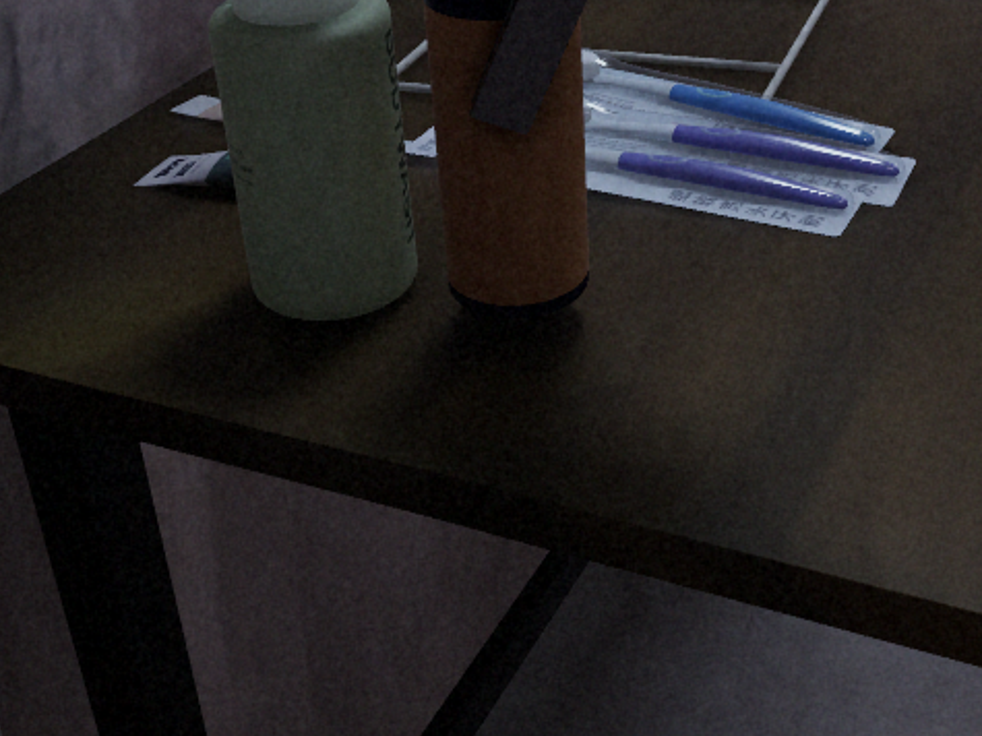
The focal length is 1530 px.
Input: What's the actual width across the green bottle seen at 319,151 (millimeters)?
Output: 69
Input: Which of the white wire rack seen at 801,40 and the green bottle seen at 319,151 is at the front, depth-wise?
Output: green bottle
